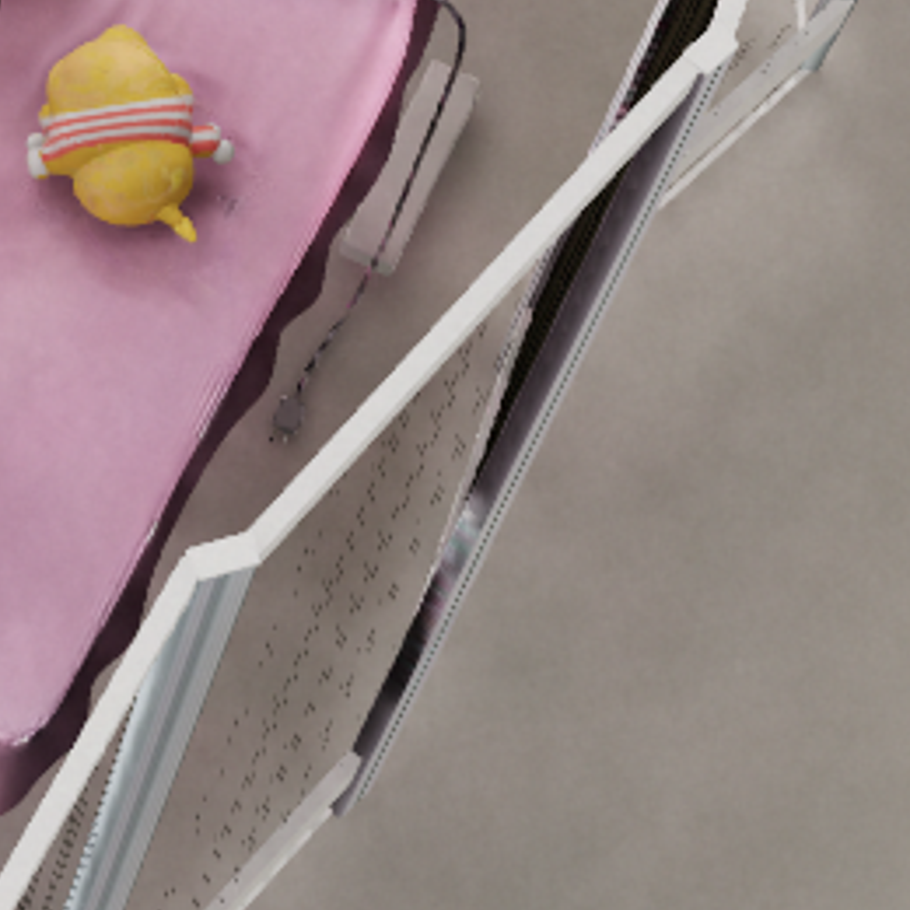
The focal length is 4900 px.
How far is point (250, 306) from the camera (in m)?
4.354
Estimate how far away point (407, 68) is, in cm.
456.5
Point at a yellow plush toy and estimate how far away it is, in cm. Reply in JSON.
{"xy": [117, 113], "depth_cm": 427.0}
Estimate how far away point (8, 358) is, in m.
4.300
